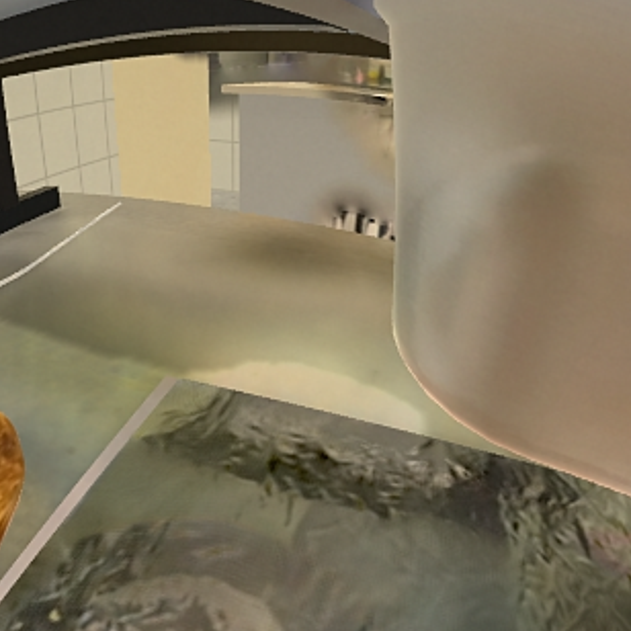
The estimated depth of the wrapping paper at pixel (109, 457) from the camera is 0.223 meters.
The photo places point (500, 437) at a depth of 0.087 meters.
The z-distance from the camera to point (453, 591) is 0.179 meters.
